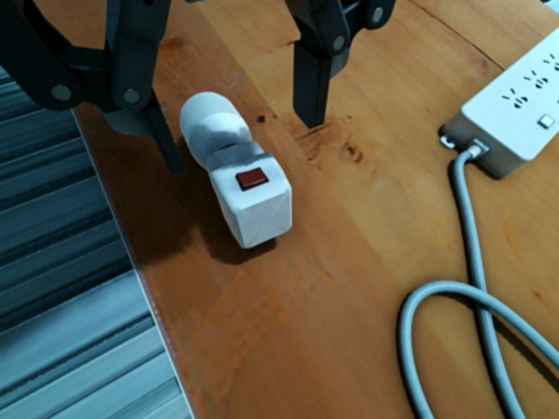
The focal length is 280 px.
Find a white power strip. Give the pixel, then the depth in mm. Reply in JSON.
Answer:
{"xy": [504, 128], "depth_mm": 247}

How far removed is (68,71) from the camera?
8.3cm

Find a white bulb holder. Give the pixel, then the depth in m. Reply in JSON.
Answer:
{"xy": [253, 193], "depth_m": 0.155}

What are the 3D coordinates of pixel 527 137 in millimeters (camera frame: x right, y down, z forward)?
(215, -63, 245)

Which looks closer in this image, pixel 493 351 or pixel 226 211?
pixel 226 211

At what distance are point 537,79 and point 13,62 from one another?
1.285 ft

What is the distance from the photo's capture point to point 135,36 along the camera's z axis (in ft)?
0.268

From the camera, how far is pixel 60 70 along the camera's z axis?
0.267 ft

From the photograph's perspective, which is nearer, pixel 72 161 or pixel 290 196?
pixel 290 196

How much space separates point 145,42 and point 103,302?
0.588 ft

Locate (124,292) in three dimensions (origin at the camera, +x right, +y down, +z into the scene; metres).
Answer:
(-0.109, 0.059, 0.199)

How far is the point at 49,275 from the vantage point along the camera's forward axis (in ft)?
0.656

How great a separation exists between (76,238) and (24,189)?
64 mm

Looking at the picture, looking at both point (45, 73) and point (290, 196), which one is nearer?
point (45, 73)

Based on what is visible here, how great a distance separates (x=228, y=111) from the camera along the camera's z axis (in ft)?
0.674

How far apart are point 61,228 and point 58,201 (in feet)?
0.079

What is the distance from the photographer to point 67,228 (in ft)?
0.714

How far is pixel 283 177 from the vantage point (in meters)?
0.162

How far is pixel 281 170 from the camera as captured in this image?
16.6 centimetres
